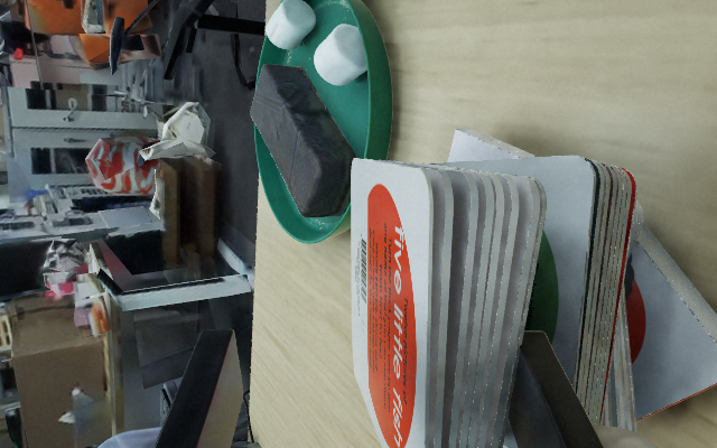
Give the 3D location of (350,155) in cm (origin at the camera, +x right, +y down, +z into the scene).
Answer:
(-0.6, -4.6, 34.7)

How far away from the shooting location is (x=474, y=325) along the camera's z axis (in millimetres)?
112

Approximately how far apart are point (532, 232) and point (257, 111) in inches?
13.28

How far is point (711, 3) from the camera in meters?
0.170

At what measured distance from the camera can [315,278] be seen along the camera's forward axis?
1.392 feet

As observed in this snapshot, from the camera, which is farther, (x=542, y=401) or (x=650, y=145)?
(x=650, y=145)

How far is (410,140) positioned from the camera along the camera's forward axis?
0.308m

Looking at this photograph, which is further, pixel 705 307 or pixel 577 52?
pixel 577 52

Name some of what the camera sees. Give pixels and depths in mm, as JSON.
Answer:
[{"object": "dark grey rectangular block", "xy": [297, 118], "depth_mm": 361}, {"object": "white marshmallow", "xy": [283, 31], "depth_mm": 380}]

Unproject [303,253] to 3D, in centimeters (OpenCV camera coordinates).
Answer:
(-4.7, 2.5, 44.1)

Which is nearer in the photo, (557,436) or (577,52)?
(557,436)

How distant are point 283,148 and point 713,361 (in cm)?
28.5

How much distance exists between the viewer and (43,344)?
5.383ft

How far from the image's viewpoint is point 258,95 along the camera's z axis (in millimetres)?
410

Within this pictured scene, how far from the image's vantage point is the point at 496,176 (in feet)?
0.385

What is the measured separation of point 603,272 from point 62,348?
1.858 meters

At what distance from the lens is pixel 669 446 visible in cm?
19.0

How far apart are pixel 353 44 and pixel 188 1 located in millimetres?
1557
